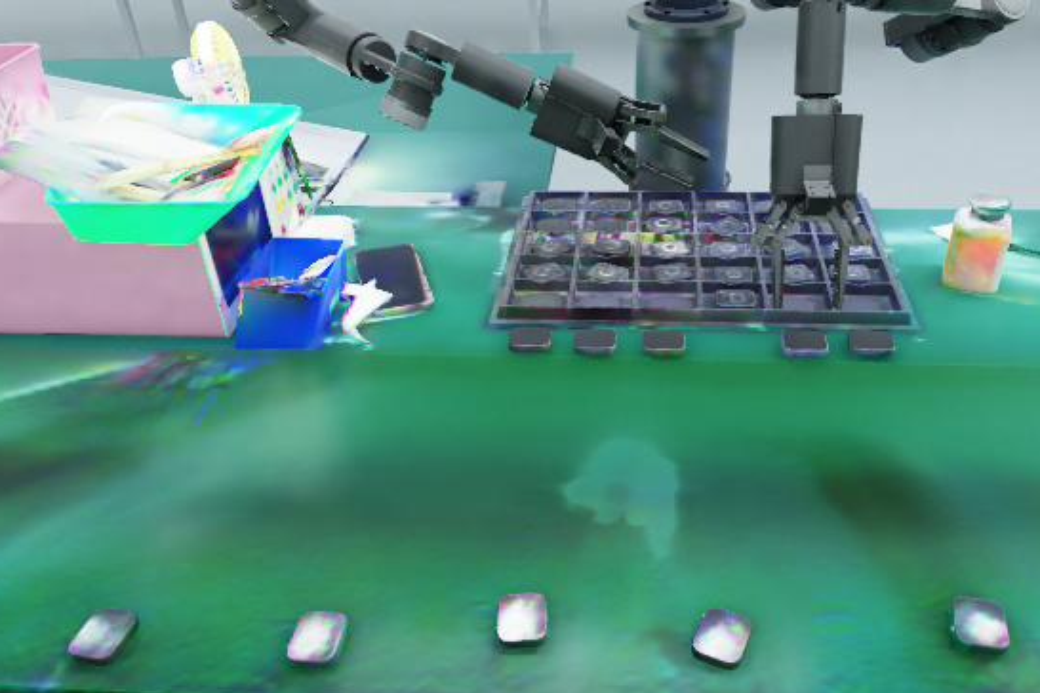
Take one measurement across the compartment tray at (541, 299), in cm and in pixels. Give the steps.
Real size ≈ 48.2 cm
Edge pixels: (506, 257), (892, 261)
Size in the image = sqrt((892 - 506)^2 + (261 - 257)^2) = 386 px
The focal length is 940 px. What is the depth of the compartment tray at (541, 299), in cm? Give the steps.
Distance from the camera = focal length * real size / size in the image = 940 * 48.2 / 386 = 117.4 cm
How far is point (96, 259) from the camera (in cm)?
104.4
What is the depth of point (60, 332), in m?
1.108
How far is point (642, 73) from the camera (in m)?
1.497
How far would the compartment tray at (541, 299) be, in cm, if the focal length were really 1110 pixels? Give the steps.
Distance from the camera = focal length * real size / size in the image = 1110 * 48.2 / 386 = 138.6 cm
